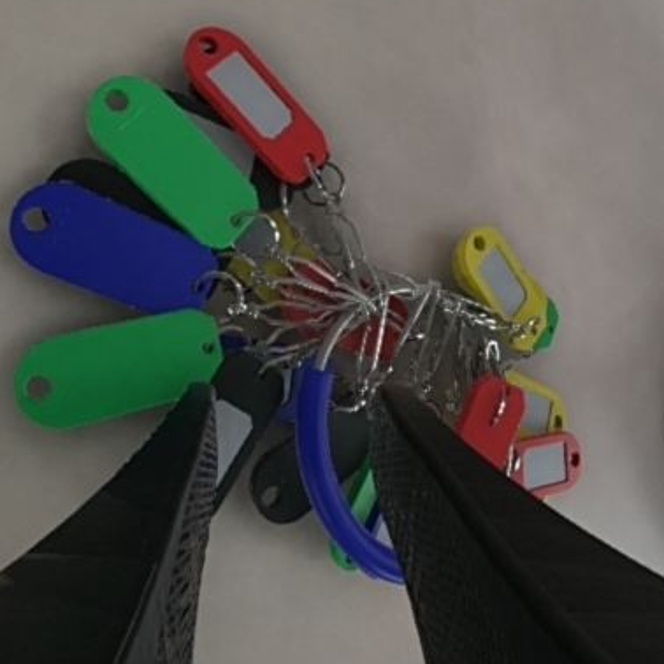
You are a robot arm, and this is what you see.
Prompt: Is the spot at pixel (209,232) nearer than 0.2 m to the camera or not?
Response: yep

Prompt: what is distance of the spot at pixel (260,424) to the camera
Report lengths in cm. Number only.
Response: 12.6

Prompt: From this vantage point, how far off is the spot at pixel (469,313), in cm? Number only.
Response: 16.1

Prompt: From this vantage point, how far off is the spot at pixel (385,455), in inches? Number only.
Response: 3.7

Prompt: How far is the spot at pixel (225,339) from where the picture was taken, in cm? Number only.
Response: 12.3

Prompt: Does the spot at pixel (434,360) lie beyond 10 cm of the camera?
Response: yep

